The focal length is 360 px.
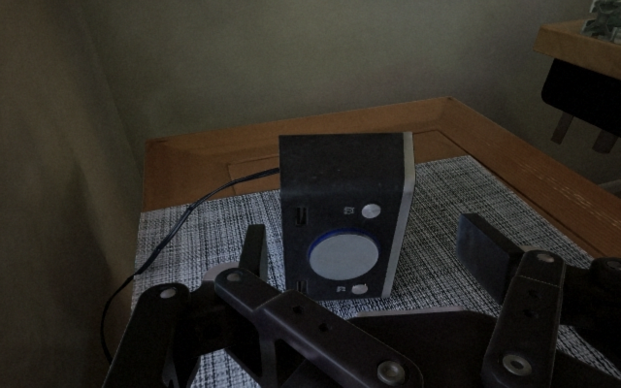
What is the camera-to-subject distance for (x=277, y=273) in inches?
10.16

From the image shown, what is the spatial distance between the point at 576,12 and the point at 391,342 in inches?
41.99

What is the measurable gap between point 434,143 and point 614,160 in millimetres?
1252

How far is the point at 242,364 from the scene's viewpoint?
109 mm

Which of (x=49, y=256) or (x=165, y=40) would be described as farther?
(x=165, y=40)

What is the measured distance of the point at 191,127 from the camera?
71.0 centimetres

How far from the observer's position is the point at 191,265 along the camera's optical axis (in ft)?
0.86

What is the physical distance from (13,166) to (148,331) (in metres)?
0.26

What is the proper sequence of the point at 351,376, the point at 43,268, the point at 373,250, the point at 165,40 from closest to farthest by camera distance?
the point at 351,376 < the point at 373,250 < the point at 43,268 < the point at 165,40

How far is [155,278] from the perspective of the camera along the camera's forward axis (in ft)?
0.83

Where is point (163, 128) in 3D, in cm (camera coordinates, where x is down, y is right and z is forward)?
(-12.6, -28.3, 69.4)

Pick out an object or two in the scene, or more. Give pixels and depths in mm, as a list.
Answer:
- black alarm clock (327,239): 194 mm
- clock power cable (204,198): 245 mm

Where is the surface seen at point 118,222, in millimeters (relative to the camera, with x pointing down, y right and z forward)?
(41, -277, 520)

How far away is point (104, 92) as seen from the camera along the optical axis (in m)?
0.58

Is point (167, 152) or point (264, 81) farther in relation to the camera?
point (264, 81)

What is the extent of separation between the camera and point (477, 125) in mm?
446

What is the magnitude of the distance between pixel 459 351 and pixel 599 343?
0.06 metres

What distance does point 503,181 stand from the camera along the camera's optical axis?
1.162 ft
